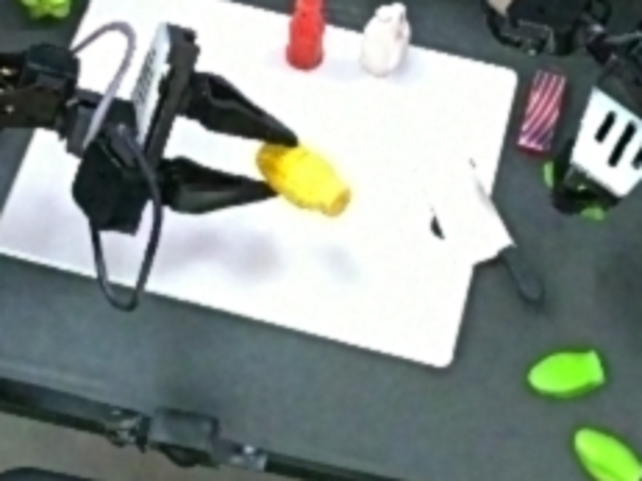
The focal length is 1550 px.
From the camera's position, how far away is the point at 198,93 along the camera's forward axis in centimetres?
105.7

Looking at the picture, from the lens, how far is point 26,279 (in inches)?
45.41

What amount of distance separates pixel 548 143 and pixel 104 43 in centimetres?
36.8

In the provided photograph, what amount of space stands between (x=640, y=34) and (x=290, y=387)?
35.7 centimetres

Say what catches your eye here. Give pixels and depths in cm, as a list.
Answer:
- yellow corn [279,165]: 110.0 cm
- toy cleaver [462,201]: 120.0 cm

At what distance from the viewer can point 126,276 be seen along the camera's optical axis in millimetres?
1152

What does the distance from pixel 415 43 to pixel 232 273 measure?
26.9 centimetres

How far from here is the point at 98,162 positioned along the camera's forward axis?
3.258 ft

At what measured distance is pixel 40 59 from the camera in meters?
1.037

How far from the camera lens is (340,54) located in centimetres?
126.6

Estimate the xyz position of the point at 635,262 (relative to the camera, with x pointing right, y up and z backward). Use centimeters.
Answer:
(24.3, -1.7, -119.1)

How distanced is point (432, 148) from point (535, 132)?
8.4 cm

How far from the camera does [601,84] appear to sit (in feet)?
3.356

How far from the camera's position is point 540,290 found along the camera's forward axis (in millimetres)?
1152

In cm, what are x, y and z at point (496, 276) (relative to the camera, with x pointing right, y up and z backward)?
(13.4, -2.8, -117.8)
